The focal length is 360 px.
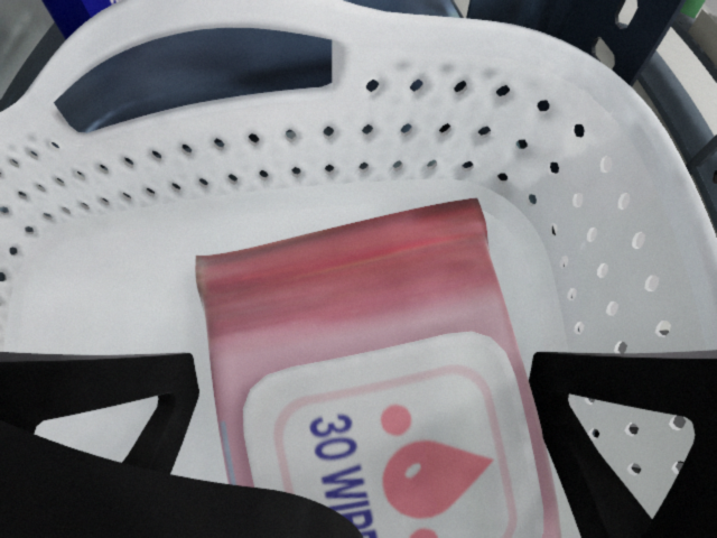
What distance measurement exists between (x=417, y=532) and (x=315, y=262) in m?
0.08

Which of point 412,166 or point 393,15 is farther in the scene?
point 412,166

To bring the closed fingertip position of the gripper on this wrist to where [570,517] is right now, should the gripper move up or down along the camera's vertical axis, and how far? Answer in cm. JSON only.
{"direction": "down", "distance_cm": 5.4}

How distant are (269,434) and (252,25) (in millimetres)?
101

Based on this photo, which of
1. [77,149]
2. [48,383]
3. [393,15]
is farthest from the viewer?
[77,149]

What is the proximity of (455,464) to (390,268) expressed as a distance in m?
0.06

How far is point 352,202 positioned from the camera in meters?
0.13

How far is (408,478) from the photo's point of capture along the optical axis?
0.07 meters

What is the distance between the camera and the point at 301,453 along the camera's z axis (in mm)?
76

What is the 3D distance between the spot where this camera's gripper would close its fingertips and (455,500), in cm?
4.1

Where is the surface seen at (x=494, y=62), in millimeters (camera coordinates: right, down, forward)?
(38, -57, 84)

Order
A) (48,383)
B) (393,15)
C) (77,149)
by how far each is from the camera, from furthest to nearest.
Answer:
(77,149), (393,15), (48,383)

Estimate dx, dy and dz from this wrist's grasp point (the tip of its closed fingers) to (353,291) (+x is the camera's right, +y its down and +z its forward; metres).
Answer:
(-0.003, -0.025, 0.000)

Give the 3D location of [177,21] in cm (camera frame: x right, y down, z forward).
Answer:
(-4.6, -6.3, 7.0)

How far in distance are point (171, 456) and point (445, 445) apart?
6.9cm

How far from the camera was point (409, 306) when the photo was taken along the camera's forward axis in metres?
0.10

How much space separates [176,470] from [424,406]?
86mm

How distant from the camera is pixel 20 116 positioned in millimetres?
77

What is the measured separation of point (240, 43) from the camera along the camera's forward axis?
0.580 ft

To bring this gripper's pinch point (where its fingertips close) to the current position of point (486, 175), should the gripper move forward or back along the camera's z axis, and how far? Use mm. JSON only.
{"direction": "forward", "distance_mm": 26}

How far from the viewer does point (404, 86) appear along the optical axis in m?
0.09

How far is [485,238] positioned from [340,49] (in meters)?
0.07

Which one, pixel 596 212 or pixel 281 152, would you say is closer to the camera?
pixel 596 212

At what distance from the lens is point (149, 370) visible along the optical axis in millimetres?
72

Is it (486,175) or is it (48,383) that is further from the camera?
(486,175)

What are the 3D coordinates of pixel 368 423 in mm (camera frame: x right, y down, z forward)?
(2, 36, 79)

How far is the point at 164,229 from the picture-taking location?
13.0cm
